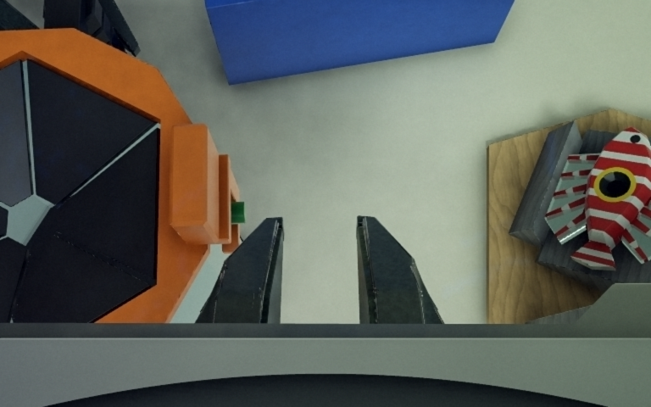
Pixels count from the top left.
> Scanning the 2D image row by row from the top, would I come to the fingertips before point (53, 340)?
Yes
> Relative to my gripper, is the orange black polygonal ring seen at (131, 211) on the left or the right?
left
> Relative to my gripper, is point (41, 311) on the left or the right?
left
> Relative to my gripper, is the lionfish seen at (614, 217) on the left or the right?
right
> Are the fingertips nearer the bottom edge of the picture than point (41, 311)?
No
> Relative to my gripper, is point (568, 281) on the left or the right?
right
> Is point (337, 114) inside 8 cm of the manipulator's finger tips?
No
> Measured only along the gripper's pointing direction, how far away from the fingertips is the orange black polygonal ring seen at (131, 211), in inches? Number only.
1.4
